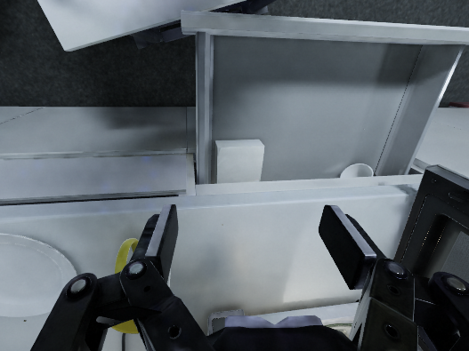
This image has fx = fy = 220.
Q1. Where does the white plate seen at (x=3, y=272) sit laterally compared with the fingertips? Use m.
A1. 0.364 metres to the left, roughly.

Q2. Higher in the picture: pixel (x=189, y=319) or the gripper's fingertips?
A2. In the picture, the gripper's fingertips appear higher than pixel (x=189, y=319).

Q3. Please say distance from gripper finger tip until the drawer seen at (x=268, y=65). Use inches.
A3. 16.0 inches.

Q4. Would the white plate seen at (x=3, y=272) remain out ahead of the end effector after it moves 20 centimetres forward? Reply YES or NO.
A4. NO

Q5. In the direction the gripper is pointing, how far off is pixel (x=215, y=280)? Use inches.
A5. About 7.0 inches.

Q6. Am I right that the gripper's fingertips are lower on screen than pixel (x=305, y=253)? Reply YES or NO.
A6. NO.

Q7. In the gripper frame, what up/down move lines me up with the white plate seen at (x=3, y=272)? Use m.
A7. The gripper should go 0.230 metres down.

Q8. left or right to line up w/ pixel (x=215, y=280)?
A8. My answer: left.

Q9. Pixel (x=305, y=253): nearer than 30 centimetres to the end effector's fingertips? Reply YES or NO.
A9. NO

